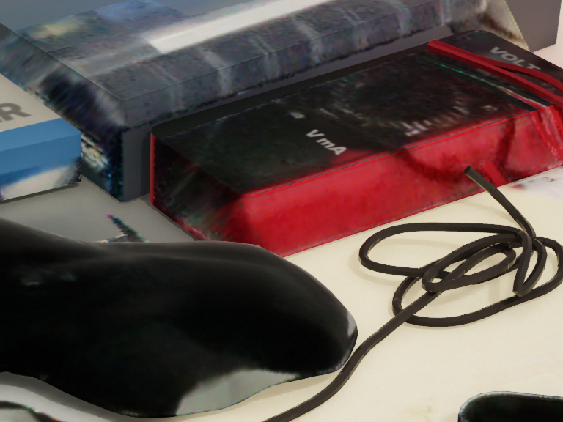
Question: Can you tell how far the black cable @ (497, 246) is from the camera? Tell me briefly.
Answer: Roughly 666mm.

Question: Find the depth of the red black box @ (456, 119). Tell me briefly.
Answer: Around 713mm.

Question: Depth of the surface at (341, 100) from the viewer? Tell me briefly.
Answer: Around 724mm.

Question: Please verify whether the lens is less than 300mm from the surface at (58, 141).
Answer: no

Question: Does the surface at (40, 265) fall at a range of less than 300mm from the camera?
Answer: no

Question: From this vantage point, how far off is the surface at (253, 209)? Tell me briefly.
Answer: Estimated at 652mm.

